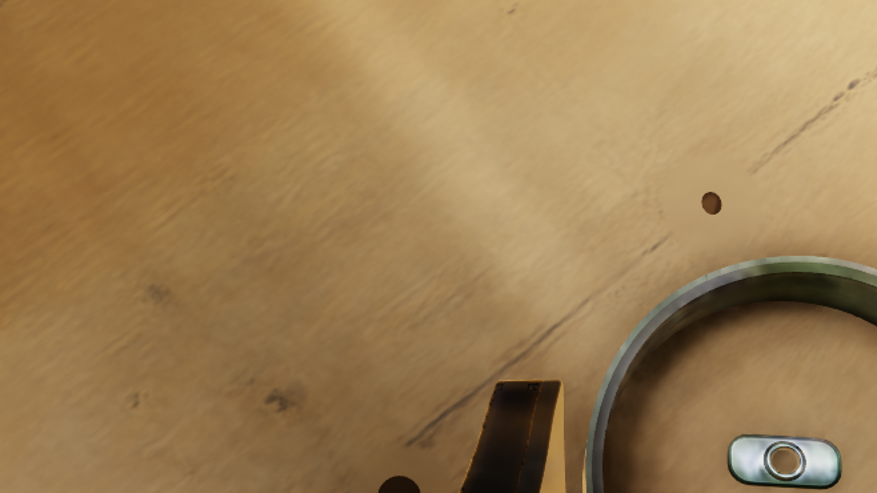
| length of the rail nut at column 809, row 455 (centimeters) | 2 |
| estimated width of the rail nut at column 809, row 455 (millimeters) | 10 |
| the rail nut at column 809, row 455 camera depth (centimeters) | 29 |
